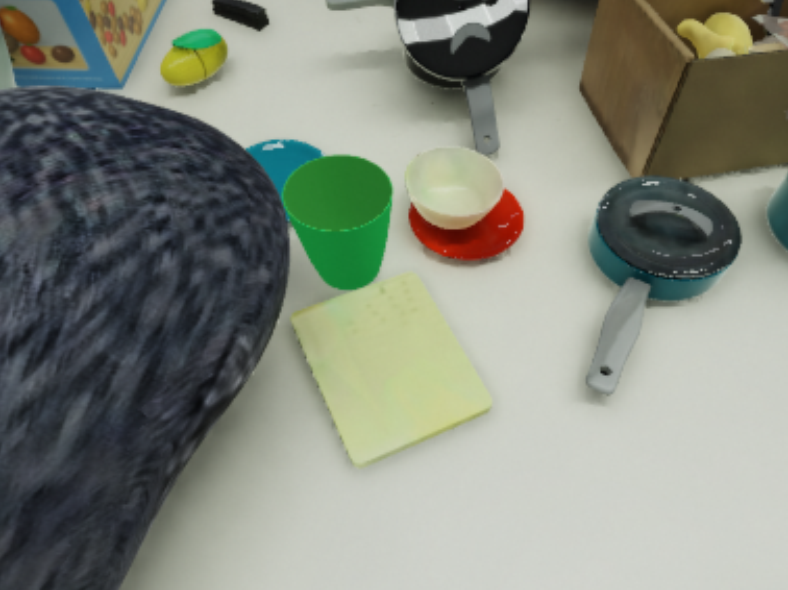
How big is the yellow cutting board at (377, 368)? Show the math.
True span ≈ 10.7 cm
Opposite edges: (321, 393), (454, 335)
Span in pixels = sqrt((454 - 321)^2 + (393 - 335)^2) = 145 px
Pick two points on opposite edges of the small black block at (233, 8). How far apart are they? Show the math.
True span ≈ 7.2 cm
Opposite edges: (212, 1), (268, 21)
Span in pixels = sqrt((268 - 212)^2 + (21 - 1)^2) = 59 px
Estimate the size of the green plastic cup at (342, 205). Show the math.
True span ≈ 9.5 cm
Opposite edges: (321, 158), (375, 277)
Span in pixels = sqrt((375 - 321)^2 + (277 - 158)^2) = 131 px
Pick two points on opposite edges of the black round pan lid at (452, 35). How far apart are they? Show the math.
True span ≈ 11.0 cm
Opposite edges: (396, 22), (514, 49)
Span in pixels = sqrt((514 - 396)^2 + (49 - 22)^2) = 121 px
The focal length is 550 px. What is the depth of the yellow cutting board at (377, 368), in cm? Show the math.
Distance = focal length * true span / span in pixels = 550 * 10.7 / 145 = 40.6 cm
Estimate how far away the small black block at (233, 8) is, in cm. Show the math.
Distance = focal length * true span / span in pixels = 550 * 7.2 / 59 = 67.1 cm
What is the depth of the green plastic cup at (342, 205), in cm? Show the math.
Distance = focal length * true span / span in pixels = 550 * 9.5 / 131 = 39.9 cm
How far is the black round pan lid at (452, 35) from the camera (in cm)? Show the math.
Distance = focal length * true span / span in pixels = 550 * 11.0 / 121 = 50.0 cm
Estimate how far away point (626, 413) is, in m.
0.389
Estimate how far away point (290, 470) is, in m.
0.364
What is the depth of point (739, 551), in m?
0.342
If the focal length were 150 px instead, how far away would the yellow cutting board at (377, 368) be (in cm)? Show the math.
Distance = focal length * true span / span in pixels = 150 * 10.7 / 145 = 11.1 cm
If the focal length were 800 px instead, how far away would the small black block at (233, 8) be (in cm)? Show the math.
Distance = focal length * true span / span in pixels = 800 * 7.2 / 59 = 97.6 cm
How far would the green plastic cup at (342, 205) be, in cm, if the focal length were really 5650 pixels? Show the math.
Distance = focal length * true span / span in pixels = 5650 * 9.5 / 131 = 409.7 cm
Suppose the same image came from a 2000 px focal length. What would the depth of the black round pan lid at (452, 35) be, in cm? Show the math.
Distance = focal length * true span / span in pixels = 2000 * 11.0 / 121 = 181.8 cm
